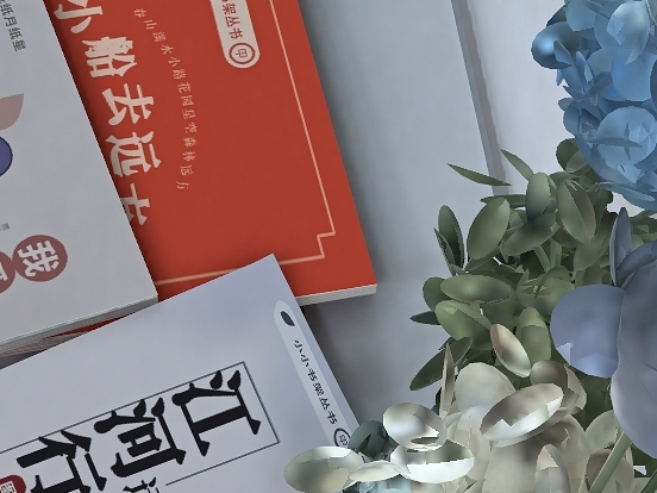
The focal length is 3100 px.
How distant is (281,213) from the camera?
1.023 meters

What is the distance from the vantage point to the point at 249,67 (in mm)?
1053

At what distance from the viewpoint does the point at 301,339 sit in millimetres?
999

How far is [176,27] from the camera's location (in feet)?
3.476

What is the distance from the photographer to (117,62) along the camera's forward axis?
1.051 m

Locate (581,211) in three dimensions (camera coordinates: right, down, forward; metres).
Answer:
(0.062, -0.009, 0.759)

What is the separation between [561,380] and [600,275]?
0.058 m

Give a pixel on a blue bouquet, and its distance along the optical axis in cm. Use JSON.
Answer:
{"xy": [580, 363], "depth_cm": 62.7}

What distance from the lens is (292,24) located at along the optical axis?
106.3 centimetres

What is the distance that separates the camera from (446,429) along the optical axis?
0.689 metres

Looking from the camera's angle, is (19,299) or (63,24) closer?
(19,299)

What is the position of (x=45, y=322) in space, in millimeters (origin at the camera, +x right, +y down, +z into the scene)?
(-90, 24, 987)

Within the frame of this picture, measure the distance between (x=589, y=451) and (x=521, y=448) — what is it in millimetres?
31

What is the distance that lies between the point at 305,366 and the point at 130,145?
0.329 feet

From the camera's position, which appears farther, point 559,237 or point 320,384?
point 320,384

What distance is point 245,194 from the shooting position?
102.6 centimetres

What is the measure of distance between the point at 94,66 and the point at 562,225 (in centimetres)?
31.7

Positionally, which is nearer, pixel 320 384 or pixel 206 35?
pixel 320 384
